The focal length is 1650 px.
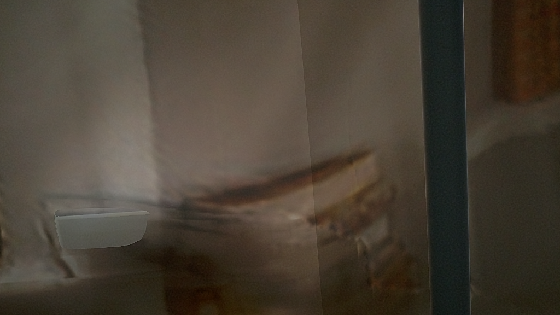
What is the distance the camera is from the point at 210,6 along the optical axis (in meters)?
0.952

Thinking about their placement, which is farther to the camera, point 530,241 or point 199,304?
point 530,241

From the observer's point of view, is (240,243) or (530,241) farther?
(530,241)

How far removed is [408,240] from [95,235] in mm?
200

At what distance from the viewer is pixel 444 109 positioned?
32.26 inches

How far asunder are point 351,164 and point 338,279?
0.078m

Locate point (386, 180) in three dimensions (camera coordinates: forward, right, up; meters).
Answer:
(1.029, 0.066, -0.014)

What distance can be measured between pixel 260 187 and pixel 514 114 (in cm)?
19.2

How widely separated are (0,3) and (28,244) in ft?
0.537

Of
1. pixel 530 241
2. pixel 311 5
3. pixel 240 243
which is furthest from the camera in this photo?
pixel 530 241

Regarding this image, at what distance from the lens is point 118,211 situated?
101.7 centimetres

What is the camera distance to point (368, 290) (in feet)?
3.465

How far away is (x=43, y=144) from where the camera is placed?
3.286 feet

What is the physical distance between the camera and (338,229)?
3.347 ft

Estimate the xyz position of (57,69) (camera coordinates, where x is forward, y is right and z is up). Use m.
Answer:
(0.974, -0.131, 0.052)

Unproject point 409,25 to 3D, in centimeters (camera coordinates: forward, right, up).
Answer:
(98.7, 7.7, 7.8)

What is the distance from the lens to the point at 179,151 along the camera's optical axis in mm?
994

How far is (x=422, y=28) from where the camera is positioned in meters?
0.800

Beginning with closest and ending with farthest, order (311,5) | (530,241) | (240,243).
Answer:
(311,5) → (240,243) → (530,241)

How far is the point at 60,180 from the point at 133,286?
0.082 meters

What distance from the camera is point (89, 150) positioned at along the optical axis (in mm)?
1004

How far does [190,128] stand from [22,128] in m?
0.102
